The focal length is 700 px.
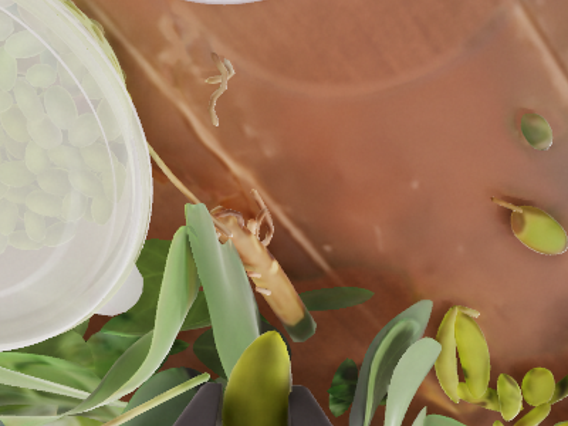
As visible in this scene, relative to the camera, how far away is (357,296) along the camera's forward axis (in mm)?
276

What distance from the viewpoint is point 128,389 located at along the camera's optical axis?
0.177 m

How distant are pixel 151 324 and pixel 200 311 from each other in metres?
0.019

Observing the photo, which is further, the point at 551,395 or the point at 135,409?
the point at 551,395

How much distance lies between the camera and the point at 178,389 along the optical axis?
0.183m

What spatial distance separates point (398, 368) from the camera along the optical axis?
256mm

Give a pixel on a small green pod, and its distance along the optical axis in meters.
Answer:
[536,227], 0.262 meters

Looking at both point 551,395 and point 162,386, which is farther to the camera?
point 551,395

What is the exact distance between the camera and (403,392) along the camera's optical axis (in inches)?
10.51

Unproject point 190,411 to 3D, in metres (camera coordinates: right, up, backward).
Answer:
(-0.013, -0.029, -0.098)

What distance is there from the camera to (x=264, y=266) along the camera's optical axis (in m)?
0.250

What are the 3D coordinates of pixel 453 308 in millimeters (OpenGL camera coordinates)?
(67, -38, -281)

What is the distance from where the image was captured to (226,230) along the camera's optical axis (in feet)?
0.757

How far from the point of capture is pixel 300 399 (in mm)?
104

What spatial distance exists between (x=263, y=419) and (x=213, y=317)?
73 mm

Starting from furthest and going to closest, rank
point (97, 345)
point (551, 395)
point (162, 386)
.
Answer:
point (551, 395), point (97, 345), point (162, 386)

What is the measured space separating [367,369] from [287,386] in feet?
0.505

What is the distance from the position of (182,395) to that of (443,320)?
0.117 m
